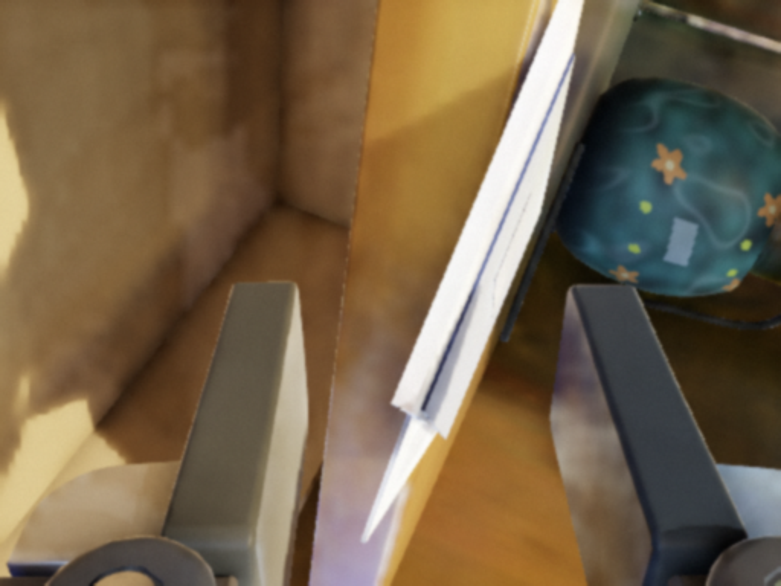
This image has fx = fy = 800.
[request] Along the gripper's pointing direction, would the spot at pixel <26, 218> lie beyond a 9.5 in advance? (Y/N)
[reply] N
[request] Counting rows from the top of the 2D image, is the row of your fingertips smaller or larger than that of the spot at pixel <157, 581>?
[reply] smaller
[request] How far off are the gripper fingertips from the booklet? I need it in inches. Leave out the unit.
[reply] 0.5
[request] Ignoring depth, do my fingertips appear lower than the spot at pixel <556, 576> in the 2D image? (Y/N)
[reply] N
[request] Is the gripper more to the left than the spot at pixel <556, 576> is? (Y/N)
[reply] Y
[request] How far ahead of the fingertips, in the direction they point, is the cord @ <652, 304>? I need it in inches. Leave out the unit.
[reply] 10.1
